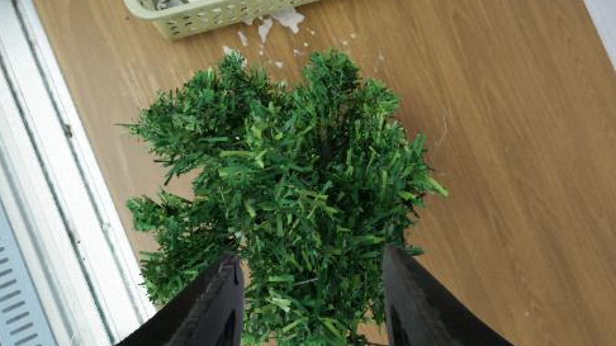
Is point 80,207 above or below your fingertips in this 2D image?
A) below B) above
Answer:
B) above
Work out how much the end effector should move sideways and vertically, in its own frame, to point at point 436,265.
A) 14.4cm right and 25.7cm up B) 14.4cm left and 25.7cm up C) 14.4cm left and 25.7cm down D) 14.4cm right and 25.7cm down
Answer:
D) 14.4cm right and 25.7cm down
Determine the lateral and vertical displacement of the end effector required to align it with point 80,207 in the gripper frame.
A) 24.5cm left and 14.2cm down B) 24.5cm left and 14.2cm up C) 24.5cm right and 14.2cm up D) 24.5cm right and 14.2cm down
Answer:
A) 24.5cm left and 14.2cm down
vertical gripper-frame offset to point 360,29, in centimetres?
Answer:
1.1cm up
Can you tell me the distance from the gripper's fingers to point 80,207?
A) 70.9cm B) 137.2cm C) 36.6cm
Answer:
C) 36.6cm
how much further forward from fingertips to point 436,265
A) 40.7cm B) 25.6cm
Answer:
B) 25.6cm
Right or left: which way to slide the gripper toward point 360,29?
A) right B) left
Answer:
A) right
